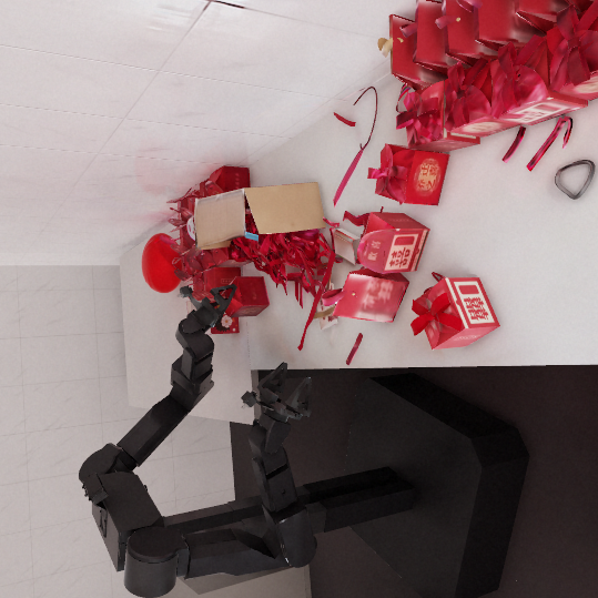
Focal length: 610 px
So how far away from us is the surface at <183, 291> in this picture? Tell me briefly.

5.6 feet from the camera.

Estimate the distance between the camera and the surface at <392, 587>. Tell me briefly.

Its depth is about 8.2 feet.

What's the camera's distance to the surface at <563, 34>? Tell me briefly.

The camera is 2.7 feet from the surface at <563, 34>.

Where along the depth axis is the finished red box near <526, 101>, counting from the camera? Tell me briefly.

Somewhere near 3.0 feet.

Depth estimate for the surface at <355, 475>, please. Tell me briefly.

It's roughly 6.6 feet from the lens.

